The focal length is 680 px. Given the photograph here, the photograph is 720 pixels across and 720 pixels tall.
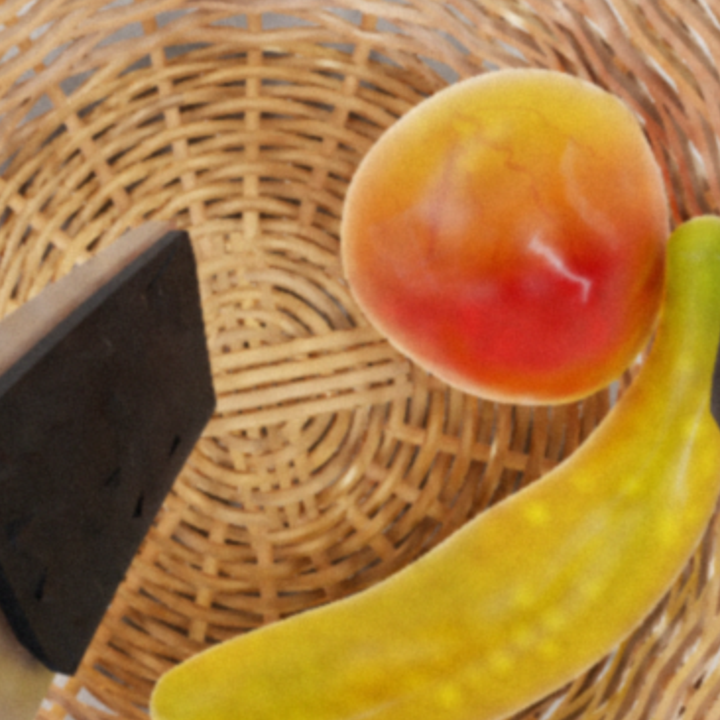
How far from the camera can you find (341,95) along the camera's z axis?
0.480 ft

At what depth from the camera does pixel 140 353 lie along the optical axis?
65 millimetres

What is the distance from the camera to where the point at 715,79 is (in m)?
0.086

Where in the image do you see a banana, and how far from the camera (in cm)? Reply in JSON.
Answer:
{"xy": [597, 549], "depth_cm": 10.2}

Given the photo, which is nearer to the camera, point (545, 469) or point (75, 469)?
point (75, 469)

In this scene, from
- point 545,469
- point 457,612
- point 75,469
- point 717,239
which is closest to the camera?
point 75,469

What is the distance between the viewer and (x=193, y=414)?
78 mm

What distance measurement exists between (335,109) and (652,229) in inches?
3.38

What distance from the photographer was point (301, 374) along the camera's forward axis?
0.144 m

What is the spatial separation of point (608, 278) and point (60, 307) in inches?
2.66

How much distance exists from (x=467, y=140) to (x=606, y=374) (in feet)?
0.137

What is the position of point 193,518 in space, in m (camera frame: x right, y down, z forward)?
(-0.037, 0.035, 0.144)

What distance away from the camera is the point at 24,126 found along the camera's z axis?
0.143 metres

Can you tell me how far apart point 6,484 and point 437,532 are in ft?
0.369

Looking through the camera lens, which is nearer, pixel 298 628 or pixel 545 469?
pixel 298 628

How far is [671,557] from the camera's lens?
0.100m

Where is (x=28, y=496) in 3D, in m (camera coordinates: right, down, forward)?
(-0.025, 0.011, 0.046)

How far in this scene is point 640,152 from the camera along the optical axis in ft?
0.295
